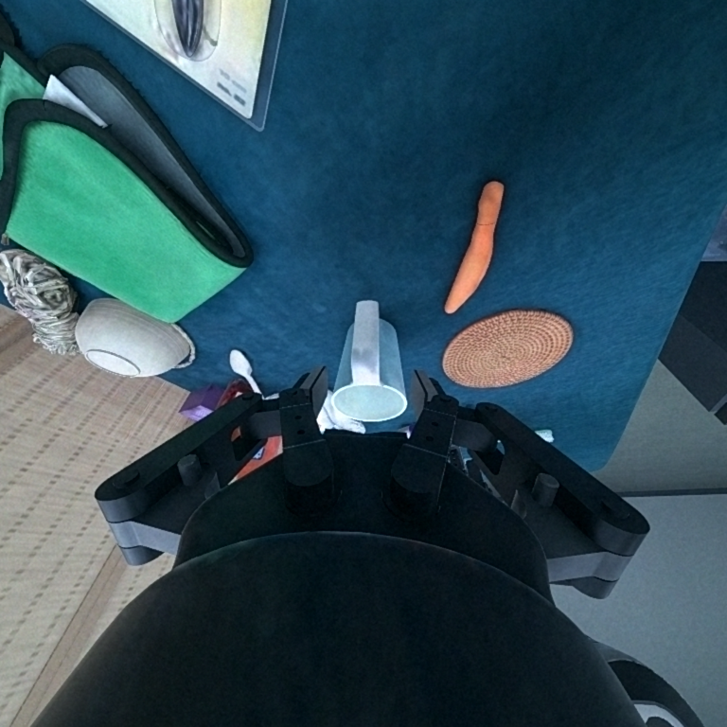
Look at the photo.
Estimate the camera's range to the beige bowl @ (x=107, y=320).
27.0 cm
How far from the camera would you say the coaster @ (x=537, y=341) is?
29.3 cm
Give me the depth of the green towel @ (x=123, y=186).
17.0 cm
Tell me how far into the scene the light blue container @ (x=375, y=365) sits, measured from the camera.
19.5 cm
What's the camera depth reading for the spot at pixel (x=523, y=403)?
42.2 cm
